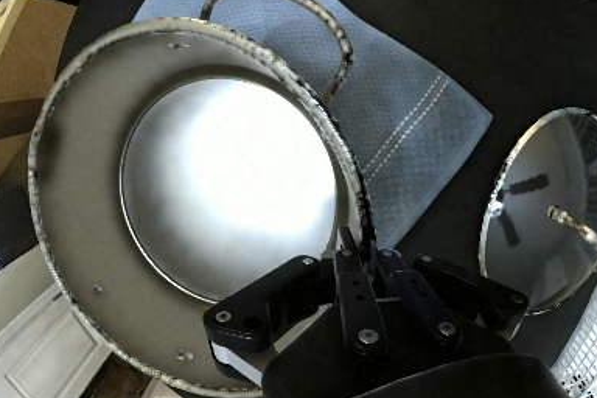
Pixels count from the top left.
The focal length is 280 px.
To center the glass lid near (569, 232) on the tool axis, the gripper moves 24.0 cm right and 1.1 cm down.
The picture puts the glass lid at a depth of 19.8 cm.
